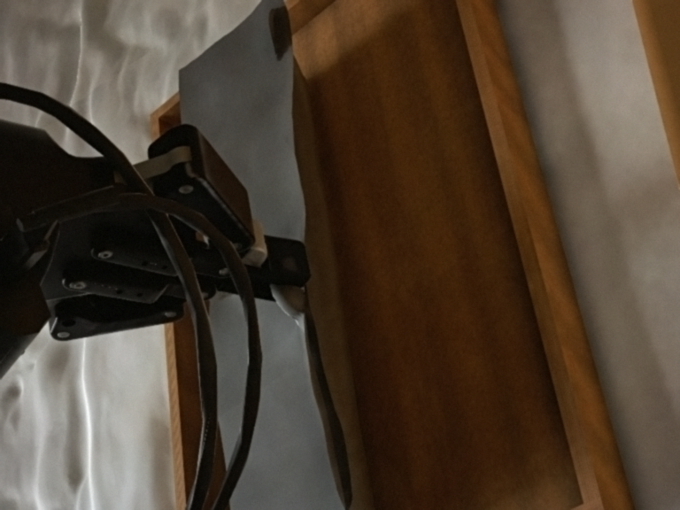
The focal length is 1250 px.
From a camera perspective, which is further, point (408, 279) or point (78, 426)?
point (78, 426)

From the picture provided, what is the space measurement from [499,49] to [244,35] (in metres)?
0.139

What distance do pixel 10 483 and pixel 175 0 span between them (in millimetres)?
358

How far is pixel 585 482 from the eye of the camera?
0.494 metres

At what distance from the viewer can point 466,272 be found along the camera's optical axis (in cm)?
59.8

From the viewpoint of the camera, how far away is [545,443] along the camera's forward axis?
0.534 meters

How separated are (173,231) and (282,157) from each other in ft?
0.713

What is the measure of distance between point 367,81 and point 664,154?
0.207 metres

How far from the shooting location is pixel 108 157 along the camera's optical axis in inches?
15.92

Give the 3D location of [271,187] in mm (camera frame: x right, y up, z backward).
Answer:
(-34, 33, -613)

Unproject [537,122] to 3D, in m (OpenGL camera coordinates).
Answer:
(0.095, 0.064, -0.608)

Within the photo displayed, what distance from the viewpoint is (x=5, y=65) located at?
1086 millimetres

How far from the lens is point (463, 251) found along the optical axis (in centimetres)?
60.4

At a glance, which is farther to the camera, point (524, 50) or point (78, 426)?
point (78, 426)

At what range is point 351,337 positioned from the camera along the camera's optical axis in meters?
0.640

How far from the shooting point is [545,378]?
545mm

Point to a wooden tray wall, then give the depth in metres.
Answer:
(510, 112), 0.601 metres
